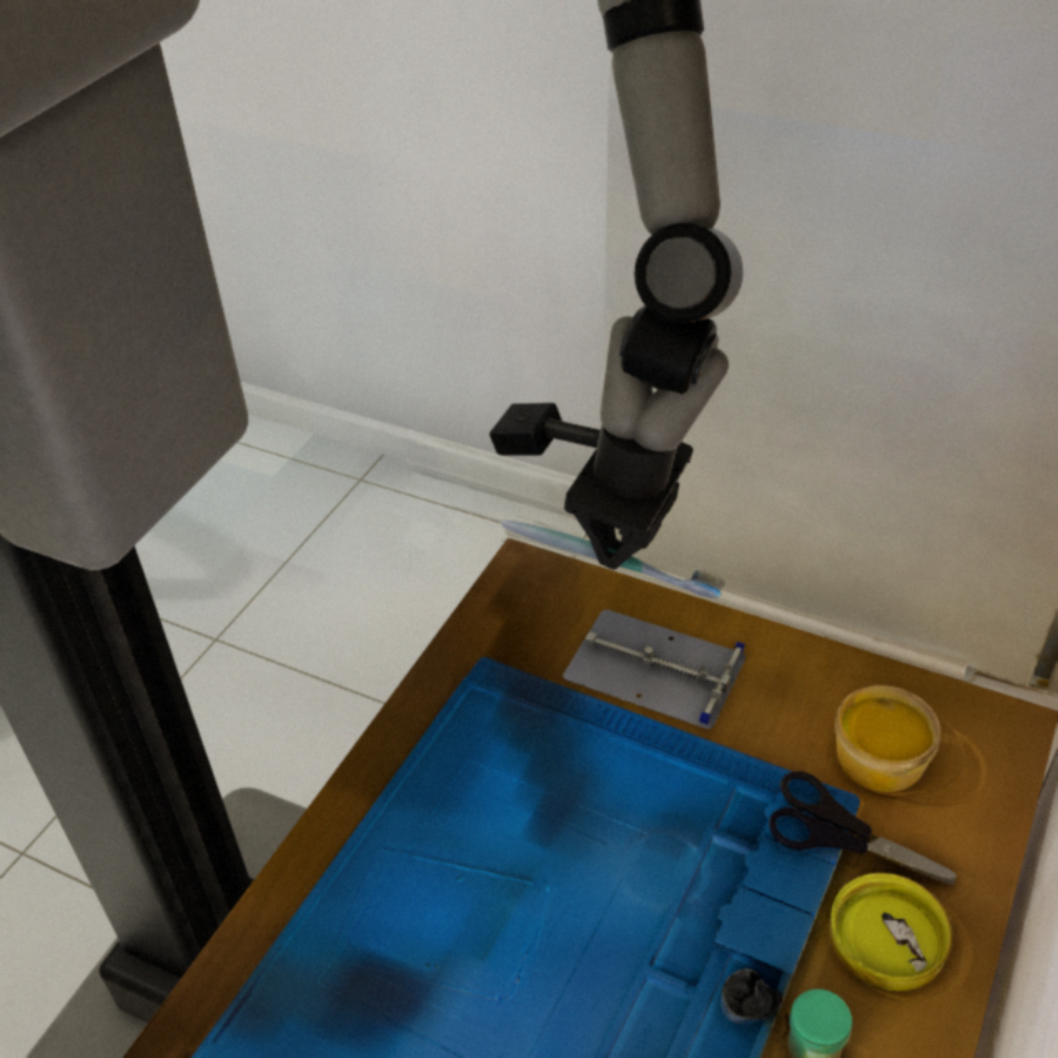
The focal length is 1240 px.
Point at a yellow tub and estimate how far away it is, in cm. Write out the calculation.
Position in the image: (882, 756)
Edge pixels: (887, 686), (887, 792)
Size in pixels = 792 − 686 = 106 px
Real size ≈ 7.5 cm
Distance from the camera = focal length × real size / size in pixels = 1240 × 7.5 / 106 = 87.7 cm
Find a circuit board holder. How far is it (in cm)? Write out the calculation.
Position in the image: (634, 653)
Edge pixels: (585, 638), (731, 688)
Size in pixels = √((731 − 585)² + (688 − 638)²) = 154 px
Real size ≈ 11.9 cm
Distance from the camera = focal length × real size / size in pixels = 1240 × 11.9 / 154 = 95.8 cm
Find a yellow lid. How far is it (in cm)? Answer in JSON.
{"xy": [871, 959], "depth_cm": 77.4}
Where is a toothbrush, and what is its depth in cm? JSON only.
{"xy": [557, 540], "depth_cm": 100.4}
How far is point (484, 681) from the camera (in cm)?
95.2
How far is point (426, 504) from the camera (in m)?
2.22
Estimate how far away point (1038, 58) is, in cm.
130.4
